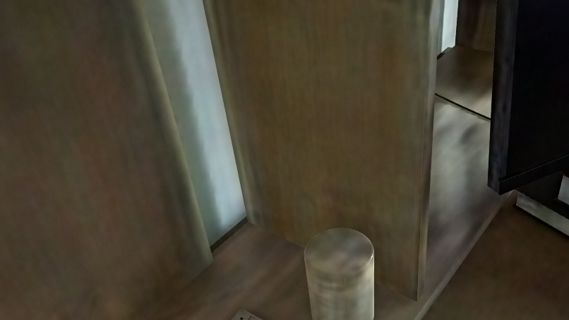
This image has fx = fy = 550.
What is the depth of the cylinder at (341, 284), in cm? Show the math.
Physical size ≈ 6.3 cm
Edge pixels: (307, 284), (373, 284)
Size in pixels = 373 − 307 = 66 px
Distance = focal length × physical size / size in pixels = 550 × 6.3 / 66 = 52.5 cm
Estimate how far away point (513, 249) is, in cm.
64.7
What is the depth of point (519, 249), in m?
0.65
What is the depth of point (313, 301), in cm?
53.1
